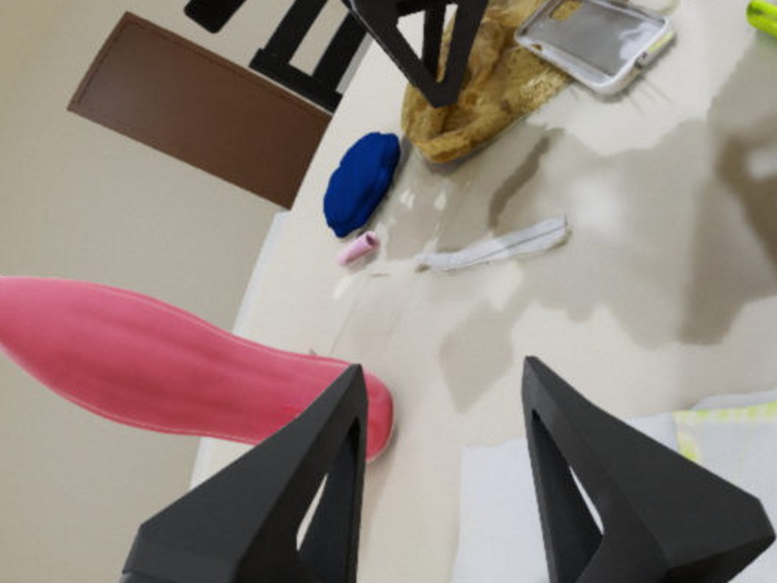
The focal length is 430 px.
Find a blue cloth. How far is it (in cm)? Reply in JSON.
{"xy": [346, 208], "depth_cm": 42.4}
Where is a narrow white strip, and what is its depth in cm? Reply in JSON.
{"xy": [543, 230], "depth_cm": 24.1}
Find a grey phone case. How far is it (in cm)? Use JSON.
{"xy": [603, 38], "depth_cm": 24.9}
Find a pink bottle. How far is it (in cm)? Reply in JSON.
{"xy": [160, 389], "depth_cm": 18.6}
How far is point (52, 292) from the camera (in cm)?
16.1
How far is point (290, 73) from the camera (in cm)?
81.9
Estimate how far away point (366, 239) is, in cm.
39.6
